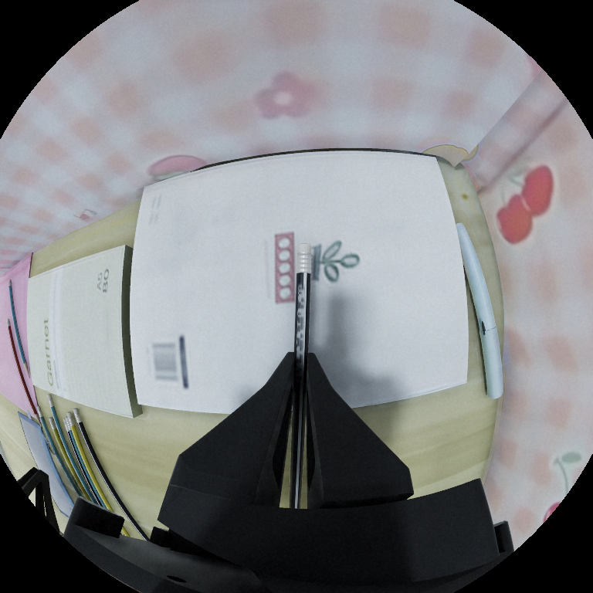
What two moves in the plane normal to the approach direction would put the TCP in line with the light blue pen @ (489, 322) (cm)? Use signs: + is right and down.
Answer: [+13.8, -0.3]
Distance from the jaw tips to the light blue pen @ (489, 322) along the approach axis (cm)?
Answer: 2.8
